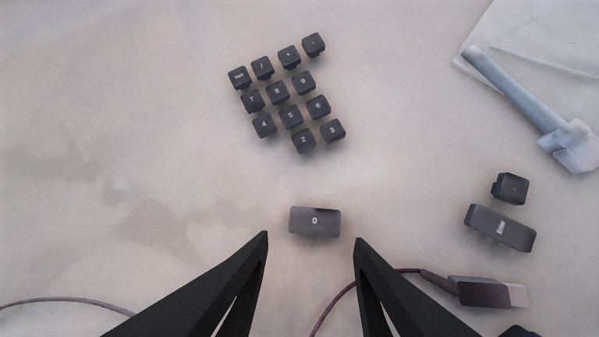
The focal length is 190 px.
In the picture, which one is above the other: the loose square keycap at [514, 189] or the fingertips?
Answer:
In the picture, the loose square keycap at [514, 189] is above the fingertips.
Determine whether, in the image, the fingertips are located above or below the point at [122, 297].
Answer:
The fingertips appear above the point at [122, 297] in the image.
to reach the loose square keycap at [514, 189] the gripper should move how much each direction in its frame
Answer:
5.1 in to the right, 0.7 in up and 1.5 in forward from the fingertips.
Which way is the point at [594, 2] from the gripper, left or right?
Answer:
Pretty sure it's right.
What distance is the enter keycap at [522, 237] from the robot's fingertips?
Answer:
Something like 5.2 in.
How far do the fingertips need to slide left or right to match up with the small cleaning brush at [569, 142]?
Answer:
Roughly 6.8 in to the right.
